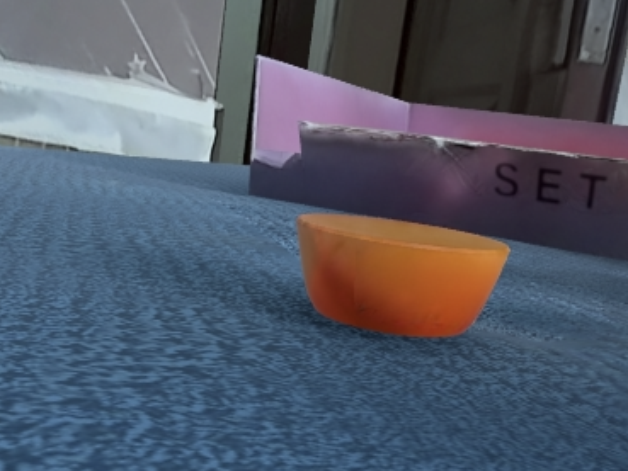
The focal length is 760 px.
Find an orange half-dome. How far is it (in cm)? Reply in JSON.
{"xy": [387, 272], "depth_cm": 12.5}
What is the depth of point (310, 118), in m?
0.44
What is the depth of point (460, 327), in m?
0.13
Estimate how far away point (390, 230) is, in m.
0.14
